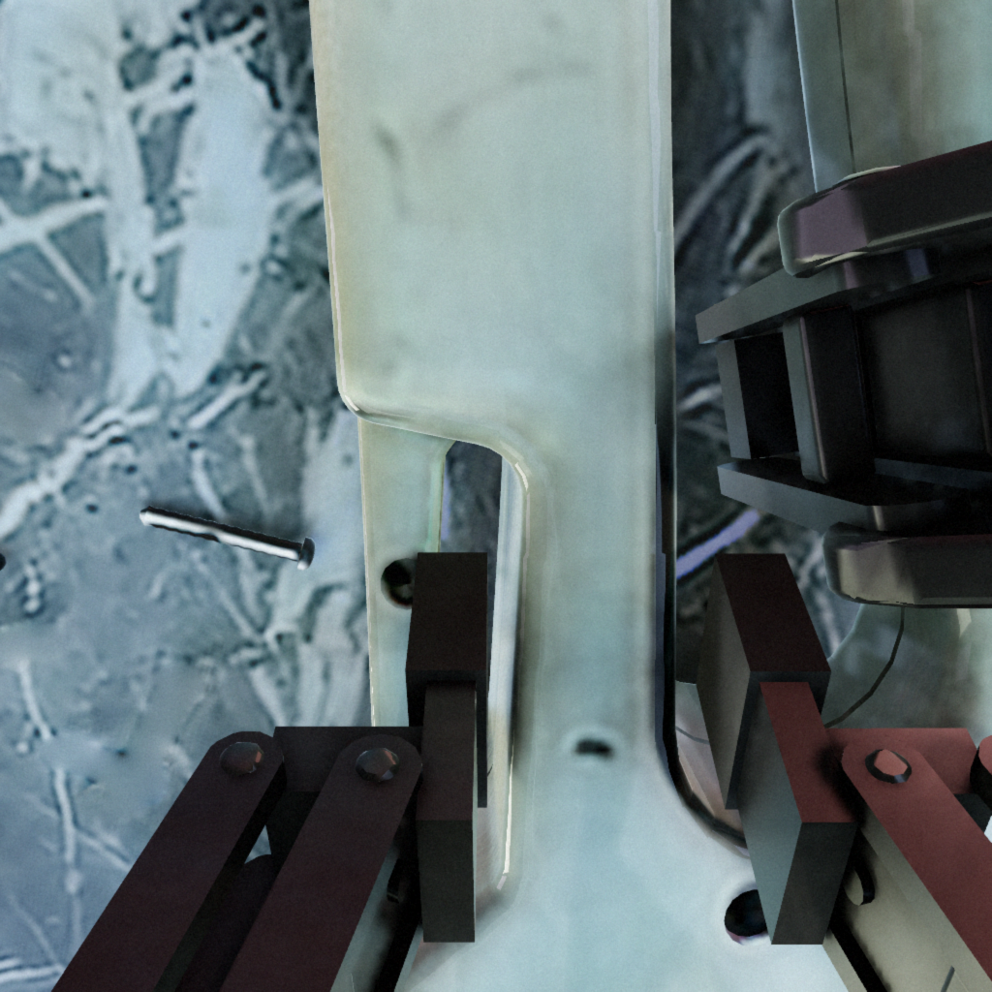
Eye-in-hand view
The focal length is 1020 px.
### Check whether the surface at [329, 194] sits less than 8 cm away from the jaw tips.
Yes.

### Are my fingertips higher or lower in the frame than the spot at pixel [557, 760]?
Higher.

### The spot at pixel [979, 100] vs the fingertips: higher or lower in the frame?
Higher.

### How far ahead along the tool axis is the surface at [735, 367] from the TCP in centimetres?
1.1 cm.

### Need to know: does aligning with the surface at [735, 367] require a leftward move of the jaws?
No.

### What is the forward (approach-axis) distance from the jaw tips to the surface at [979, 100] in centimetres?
1.9 cm.

